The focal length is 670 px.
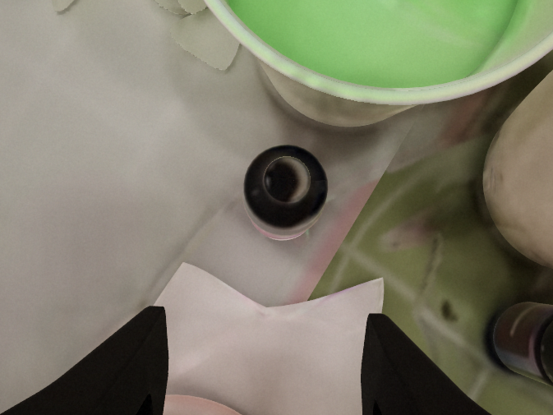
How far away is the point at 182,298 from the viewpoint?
0.646ft

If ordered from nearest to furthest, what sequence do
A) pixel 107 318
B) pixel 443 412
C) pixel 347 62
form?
1. pixel 443 412
2. pixel 347 62
3. pixel 107 318

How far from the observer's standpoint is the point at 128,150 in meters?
0.203

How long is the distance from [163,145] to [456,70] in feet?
0.307

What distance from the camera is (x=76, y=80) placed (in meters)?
0.205

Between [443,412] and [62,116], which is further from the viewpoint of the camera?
[62,116]

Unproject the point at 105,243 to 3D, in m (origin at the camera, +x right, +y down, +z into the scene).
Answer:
(-0.051, 0.011, 0.201)

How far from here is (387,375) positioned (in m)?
0.092

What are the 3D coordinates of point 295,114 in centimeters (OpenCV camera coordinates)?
(0.6, -2.8, 20.3)

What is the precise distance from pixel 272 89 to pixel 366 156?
3.5 cm

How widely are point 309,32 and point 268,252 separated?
0.246ft

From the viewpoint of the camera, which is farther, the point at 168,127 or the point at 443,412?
the point at 168,127

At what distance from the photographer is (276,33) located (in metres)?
0.147

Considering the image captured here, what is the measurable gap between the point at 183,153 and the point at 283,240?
40mm

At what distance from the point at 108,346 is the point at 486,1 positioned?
108 millimetres

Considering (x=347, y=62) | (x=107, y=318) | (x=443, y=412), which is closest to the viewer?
(x=443, y=412)

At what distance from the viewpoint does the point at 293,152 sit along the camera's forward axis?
0.487ft

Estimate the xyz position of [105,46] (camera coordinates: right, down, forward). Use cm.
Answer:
(-5.2, -4.9, 20.6)

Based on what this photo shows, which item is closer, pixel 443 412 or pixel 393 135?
pixel 443 412

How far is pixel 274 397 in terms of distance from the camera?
0.195 metres

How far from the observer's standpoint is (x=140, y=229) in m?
0.201

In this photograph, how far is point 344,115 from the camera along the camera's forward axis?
6.48 inches

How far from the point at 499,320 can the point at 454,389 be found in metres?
0.122
